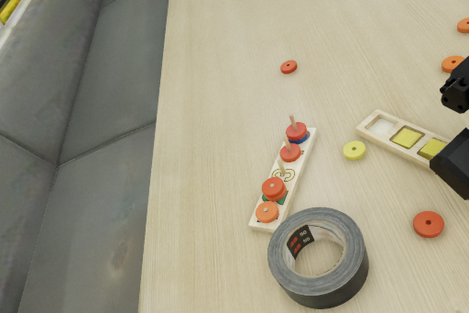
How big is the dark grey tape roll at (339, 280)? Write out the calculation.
Actual size ~ 13.3 cm
Edges: (296, 212), (342, 303)
Size in the image = sqrt((342 - 296)**2 + (303 - 212)**2) = 102 px
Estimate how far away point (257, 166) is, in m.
0.65
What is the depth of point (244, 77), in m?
0.84
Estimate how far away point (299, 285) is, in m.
0.44
